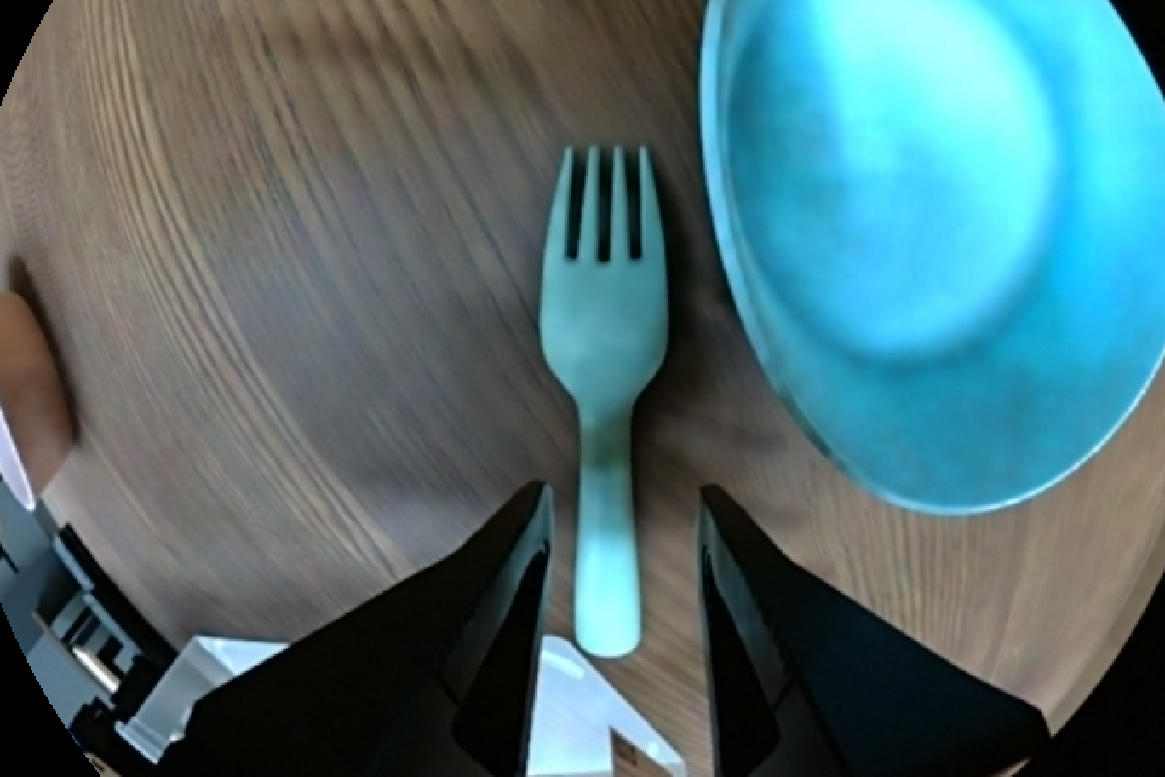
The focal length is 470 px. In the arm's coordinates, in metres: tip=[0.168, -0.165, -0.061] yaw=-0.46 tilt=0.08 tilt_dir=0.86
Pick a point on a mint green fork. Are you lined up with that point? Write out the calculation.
Mint green fork: pixel (620, 319)
Spot straight below the gripper: (624, 472)
Error right in the image ~ -0.001 m
Error up in the image ~ 0.041 m
Image right, in the arm's axes = (cos(yaw), sin(yaw)) = (cos(-0.46), sin(-0.46)) = (0.896, -0.444)
Image up, in the arm's axes = (-sin(yaw), cos(yaw)) = (0.444, 0.896)
Move = error right * image right + error up * image up = -0.001 * (0.896, -0.444) + 0.041 * (0.444, 0.896) = (0.017, 0.037) m
Target = tip + move = (0.168, -0.165) + (0.017, 0.037) = (0.185, -0.128) m
Distance to move = sqrt(0.017**2 + 0.037**2) = 0.041 m
Lined up (within 0.02 m)? 0.041 >= 0.02, so no
